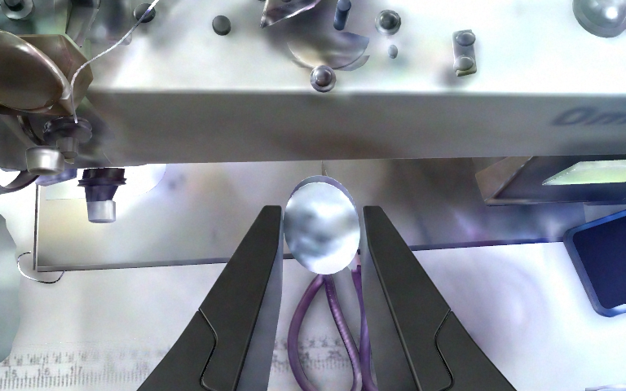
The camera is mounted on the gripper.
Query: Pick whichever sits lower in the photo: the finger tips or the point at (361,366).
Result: the point at (361,366)
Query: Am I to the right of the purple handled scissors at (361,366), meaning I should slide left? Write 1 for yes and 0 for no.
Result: 0
